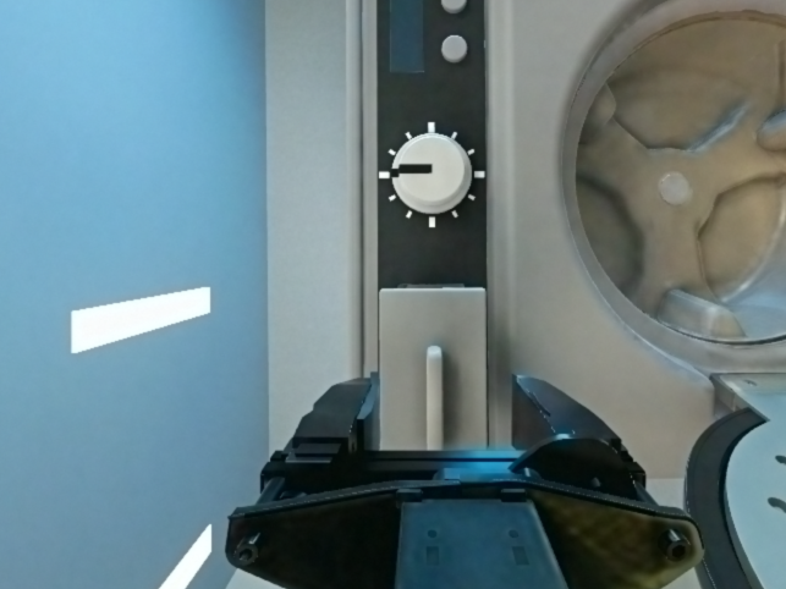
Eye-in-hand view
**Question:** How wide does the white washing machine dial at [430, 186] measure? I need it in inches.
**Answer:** 2.0 inches.

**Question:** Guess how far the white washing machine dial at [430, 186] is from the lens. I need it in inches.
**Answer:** 9.2 inches.

